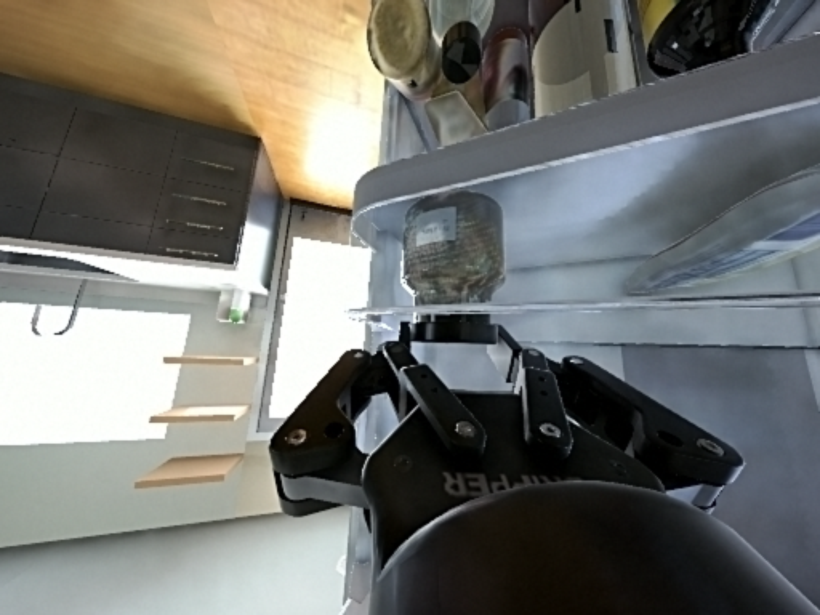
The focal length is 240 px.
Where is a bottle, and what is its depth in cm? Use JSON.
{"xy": [505, 96], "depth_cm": 26.2}
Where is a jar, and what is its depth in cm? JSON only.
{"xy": [417, 92], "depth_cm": 25.0}
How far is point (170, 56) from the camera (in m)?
1.11
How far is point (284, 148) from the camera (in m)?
1.60
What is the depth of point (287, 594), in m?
1.19
